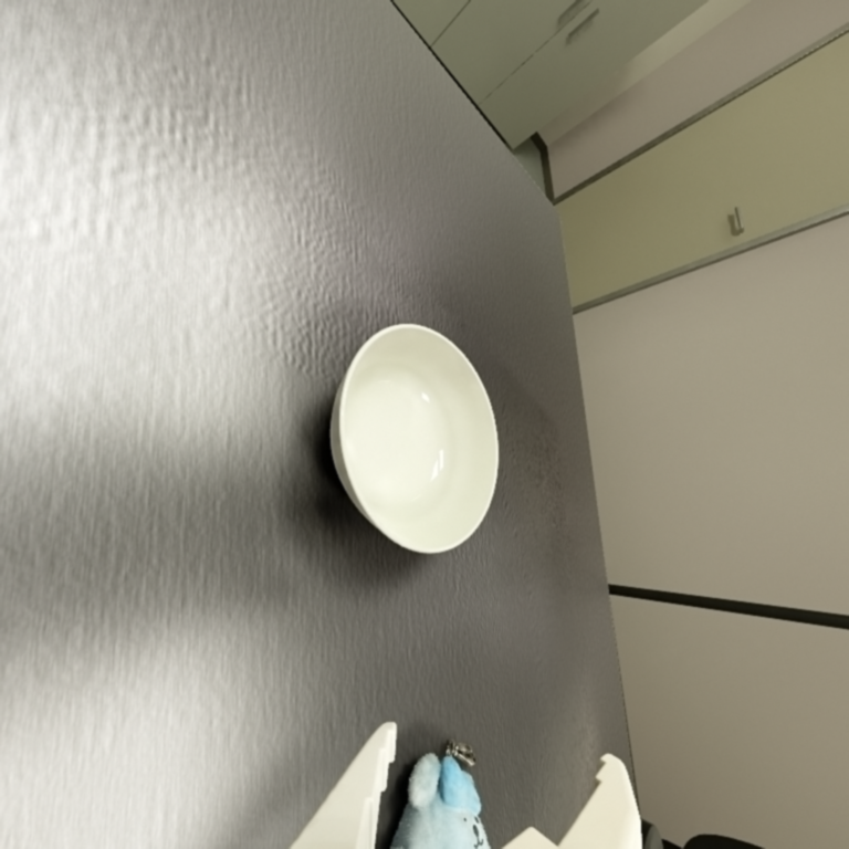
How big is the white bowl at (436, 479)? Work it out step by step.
Physical span ≈ 13.4 cm
Opposite edges: (414, 325), (414, 550)
Span in pixels = 550 − 325 = 225 px
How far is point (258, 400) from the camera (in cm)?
19.5
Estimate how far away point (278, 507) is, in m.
0.194
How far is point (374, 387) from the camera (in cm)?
24.0
